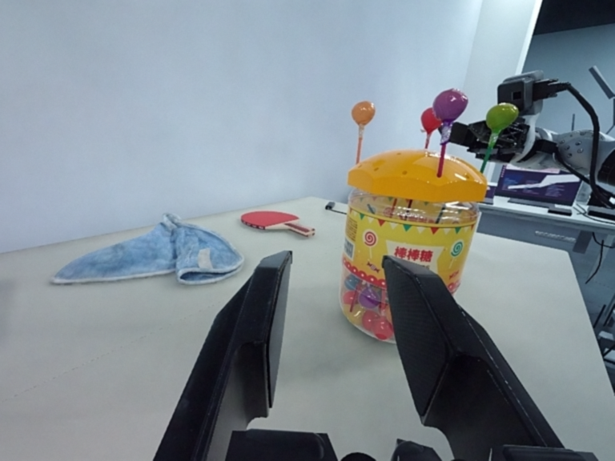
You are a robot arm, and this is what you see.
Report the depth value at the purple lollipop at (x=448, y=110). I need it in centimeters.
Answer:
22
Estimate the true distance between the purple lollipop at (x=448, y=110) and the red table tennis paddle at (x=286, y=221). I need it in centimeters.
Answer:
53
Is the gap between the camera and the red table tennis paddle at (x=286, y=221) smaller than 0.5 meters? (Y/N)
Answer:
N
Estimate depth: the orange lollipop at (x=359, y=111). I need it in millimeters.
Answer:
299
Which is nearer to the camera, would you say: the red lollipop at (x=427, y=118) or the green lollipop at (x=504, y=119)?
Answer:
green lollipop
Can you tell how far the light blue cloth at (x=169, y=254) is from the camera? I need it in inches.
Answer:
18
